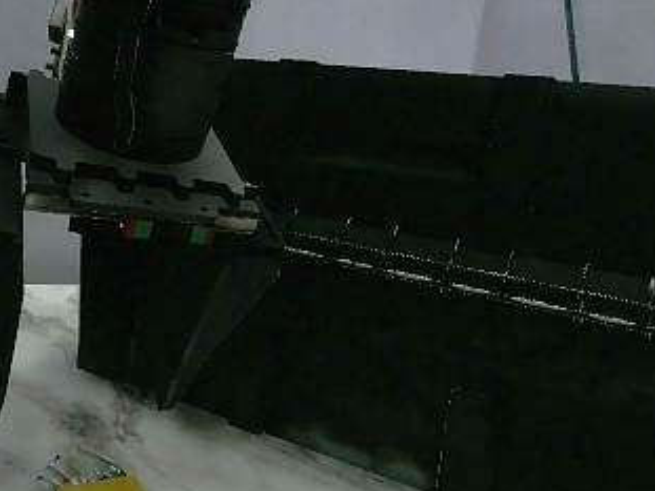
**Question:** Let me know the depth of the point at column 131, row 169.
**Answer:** 21.6 cm.

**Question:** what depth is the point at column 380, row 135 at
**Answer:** 31.7 cm.

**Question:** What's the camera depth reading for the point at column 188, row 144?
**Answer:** 23.1 cm.

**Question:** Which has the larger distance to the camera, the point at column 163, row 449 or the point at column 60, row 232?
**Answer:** The point at column 60, row 232.

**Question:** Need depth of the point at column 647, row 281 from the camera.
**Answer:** 26.9 cm.

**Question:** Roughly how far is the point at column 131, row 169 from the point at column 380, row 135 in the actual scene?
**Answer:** 14.0 cm.

